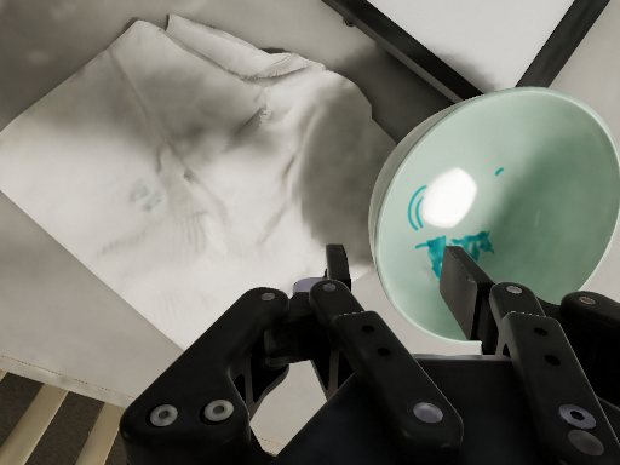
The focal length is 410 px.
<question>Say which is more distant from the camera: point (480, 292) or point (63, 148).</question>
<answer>Point (63, 148)</answer>
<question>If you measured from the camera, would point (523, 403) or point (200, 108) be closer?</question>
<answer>Point (523, 403)</answer>
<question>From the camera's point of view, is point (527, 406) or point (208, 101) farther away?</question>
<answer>Point (208, 101)</answer>
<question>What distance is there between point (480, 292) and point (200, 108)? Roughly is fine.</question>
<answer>7 in</answer>
